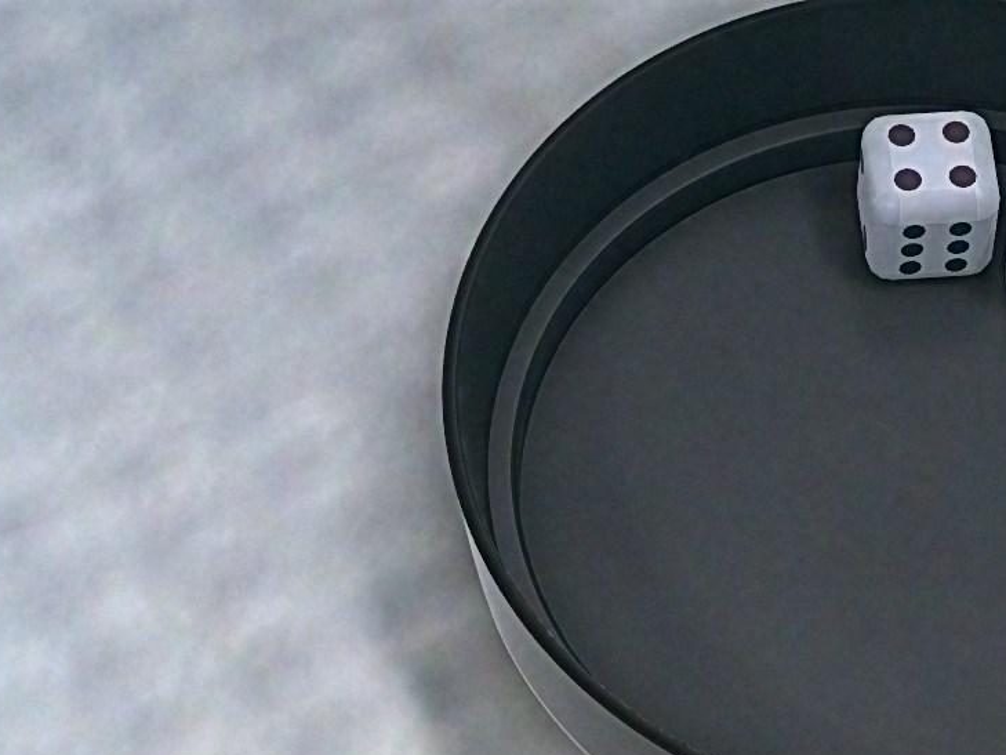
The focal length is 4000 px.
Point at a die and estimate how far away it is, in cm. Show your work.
Location: (944, 227)
Opposite edges: (923, 113), (933, 277)
Size in the image = √((933 − 923)² + (277 − 113)²) = 164 px
Actual size ≈ 1.4 cm
Distance = focal length × actual size / size in the image = 4000 × 1.4 / 164 = 34.1 cm
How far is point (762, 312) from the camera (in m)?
0.347
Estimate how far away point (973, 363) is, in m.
0.346
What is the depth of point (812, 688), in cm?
33.0
